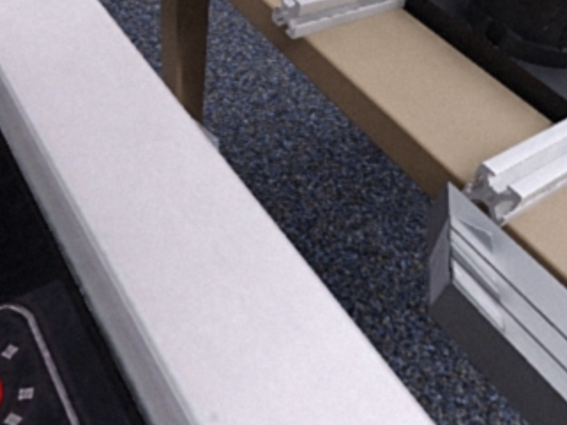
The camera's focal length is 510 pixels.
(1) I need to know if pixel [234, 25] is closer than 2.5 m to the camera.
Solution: Yes.
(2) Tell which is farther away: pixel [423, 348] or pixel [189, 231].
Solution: Pixel [423, 348].
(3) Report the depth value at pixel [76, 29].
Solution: 0.173 m.
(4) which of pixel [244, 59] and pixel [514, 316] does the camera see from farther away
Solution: Pixel [244, 59].
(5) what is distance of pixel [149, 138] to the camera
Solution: 0.147 m.
